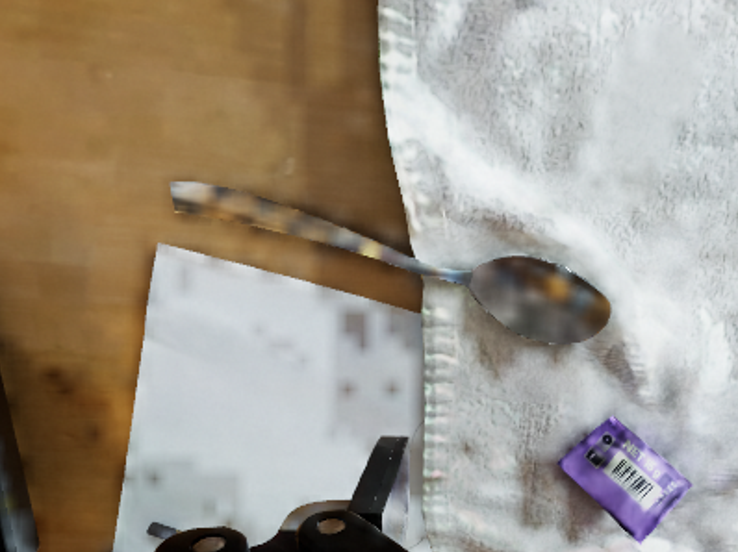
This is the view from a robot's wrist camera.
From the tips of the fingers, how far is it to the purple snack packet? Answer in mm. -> approximately 196 millimeters
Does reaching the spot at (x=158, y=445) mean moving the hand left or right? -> left
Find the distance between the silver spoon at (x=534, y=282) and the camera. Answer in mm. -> approximately 319 millimeters
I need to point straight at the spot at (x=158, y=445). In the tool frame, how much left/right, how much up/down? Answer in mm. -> 190 millimeters left; 72 millimeters down
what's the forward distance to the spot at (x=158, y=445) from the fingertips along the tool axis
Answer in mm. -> approximately 160 millimeters
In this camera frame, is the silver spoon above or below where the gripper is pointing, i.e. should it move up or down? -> up
